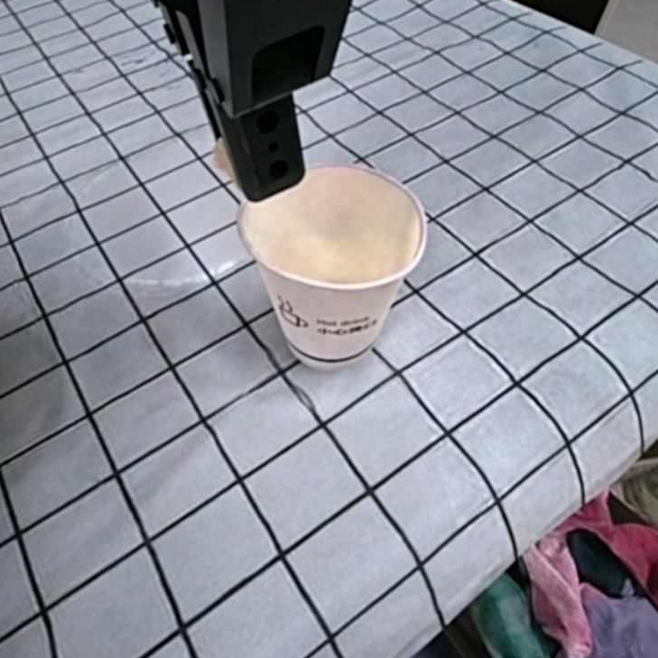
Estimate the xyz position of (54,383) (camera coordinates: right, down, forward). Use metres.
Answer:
(-0.151, 0.030, 0.242)

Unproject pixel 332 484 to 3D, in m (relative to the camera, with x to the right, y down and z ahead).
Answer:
(0.001, 0.073, 0.212)

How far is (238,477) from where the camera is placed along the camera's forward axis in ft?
0.704

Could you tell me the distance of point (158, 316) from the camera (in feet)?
0.874

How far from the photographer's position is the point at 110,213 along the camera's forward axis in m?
0.315

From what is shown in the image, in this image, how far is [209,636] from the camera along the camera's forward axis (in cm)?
17.7

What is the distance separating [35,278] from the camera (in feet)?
0.928

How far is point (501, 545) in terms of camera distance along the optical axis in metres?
0.219

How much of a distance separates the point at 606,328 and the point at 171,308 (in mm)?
246

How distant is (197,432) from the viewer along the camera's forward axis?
22.7 centimetres

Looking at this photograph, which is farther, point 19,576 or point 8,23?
point 8,23

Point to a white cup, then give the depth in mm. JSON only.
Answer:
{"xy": [306, 263], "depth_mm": 250}

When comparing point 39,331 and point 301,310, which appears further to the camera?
point 39,331

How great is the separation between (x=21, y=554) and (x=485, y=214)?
32.0cm

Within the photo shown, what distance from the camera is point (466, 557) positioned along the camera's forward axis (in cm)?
21.1

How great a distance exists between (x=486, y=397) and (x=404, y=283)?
8.3 cm

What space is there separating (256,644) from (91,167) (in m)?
0.335

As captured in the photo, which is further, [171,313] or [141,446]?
[171,313]
